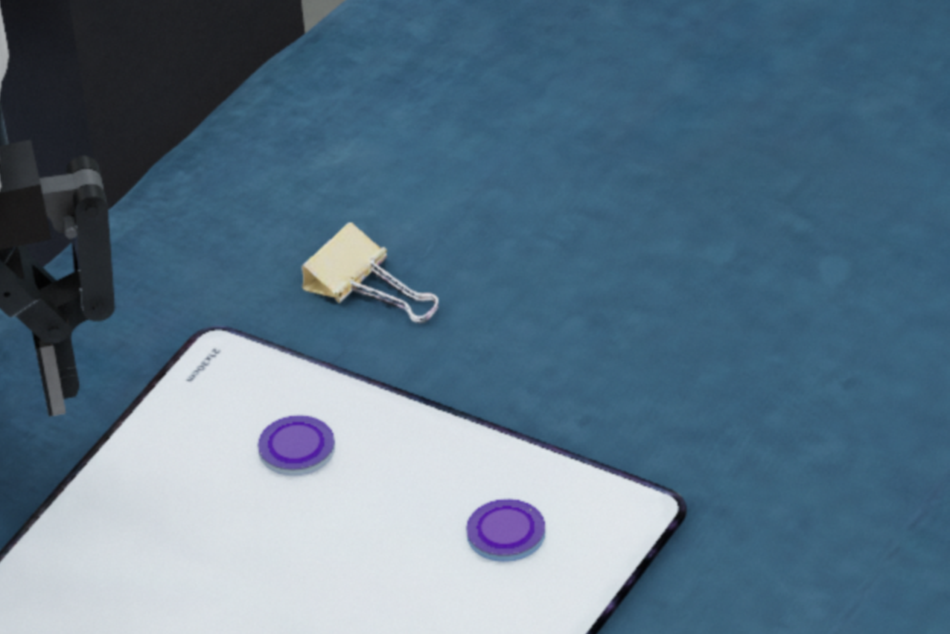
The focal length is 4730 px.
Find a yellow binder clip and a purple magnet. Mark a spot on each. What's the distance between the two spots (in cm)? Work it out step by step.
Yellow binder clip: pixel (329, 275), depth ~ 194.6 cm
Purple magnet: pixel (515, 537), depth ~ 182.5 cm
Offset in the image plane ~ 12.3 cm
Depth offset = 194.6 - 182.5 = 12.1 cm
Distance = sqrt(offset in the image plane**2 + depth offset**2) = sqrt(12.3**2 + 12.1**2) = 17.3 cm
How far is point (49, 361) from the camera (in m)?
1.764
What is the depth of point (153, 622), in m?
1.822
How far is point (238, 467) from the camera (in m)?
1.879
